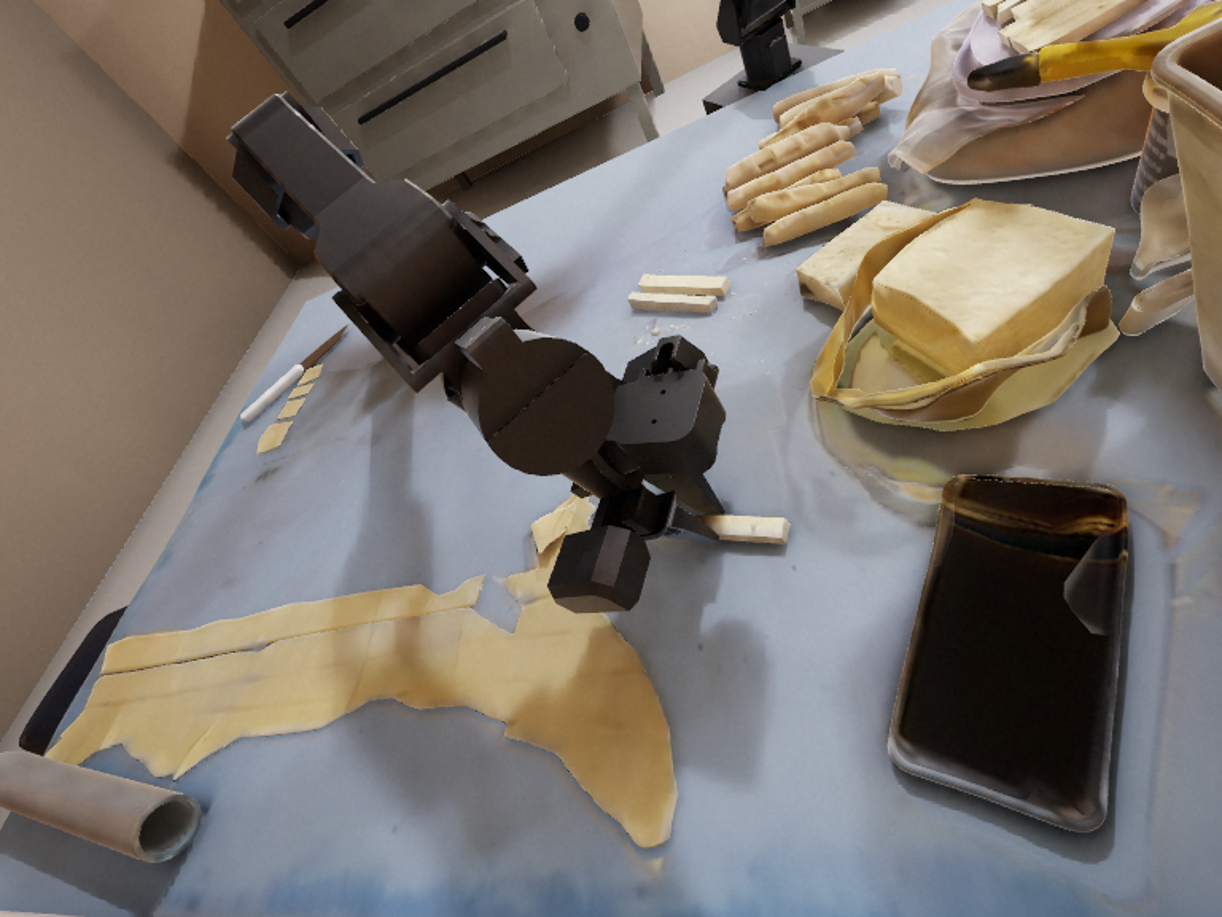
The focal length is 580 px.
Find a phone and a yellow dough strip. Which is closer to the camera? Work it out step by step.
Phone: at (1036, 750), depth ≈ 25.9 cm
Yellow dough strip: at (190, 640), depth ≈ 61.1 cm
Comparison: 25.9 < 61.1
Closer to the camera: phone
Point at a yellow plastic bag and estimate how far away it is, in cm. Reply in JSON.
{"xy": [856, 376], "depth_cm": 43.2}
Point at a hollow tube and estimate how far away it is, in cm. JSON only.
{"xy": [147, 835], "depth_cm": 46.8}
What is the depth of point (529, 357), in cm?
22.7
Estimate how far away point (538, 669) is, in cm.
40.6
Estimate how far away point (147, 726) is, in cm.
55.9
